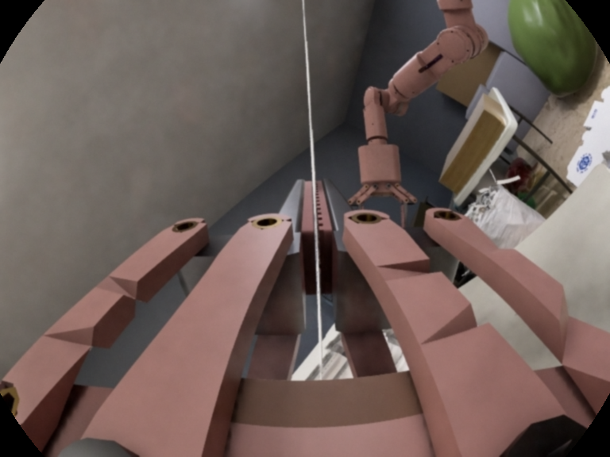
* **estimated depth of pixel (564, 231) (millimeters):** 251
* **camera range to pixel (115, 197) (millimeters):** 1404
* **pixel (303, 213) distance from lens (millimeters):** 67
* **estimated depth of pixel (444, 227) (millimeters):** 40
